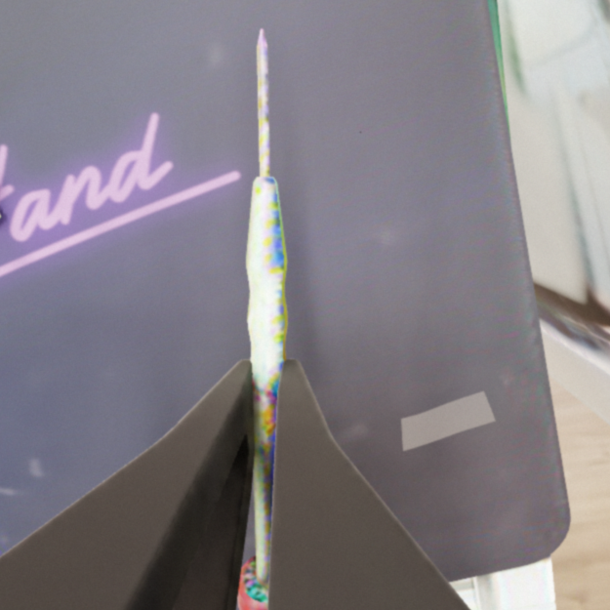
**Question:** Is the gap between the camera and the spot at 78,13 smaller than 0.087 m?
[A] Yes
[B] No
**Answer:** [B]

**Question:** How far from the camera would you say the spot at 438,96 is?
[A] 0.233 m
[B] 0.073 m
[C] 0.131 m
**Answer:** [C]

**Question:** How much distance separates the camera from the spot at 152,153?
[A] 0.136 m
[B] 0.064 m
**Answer:** [A]

**Question:** Depth of the spot at 133,287 from the viewer?
[A] 0.081 m
[B] 0.148 m
**Answer:** [B]

**Question:** Estimate how far from the lens the spot at 433,240 is.
[A] 0.086 m
[B] 0.143 m
[C] 0.239 m
**Answer:** [B]

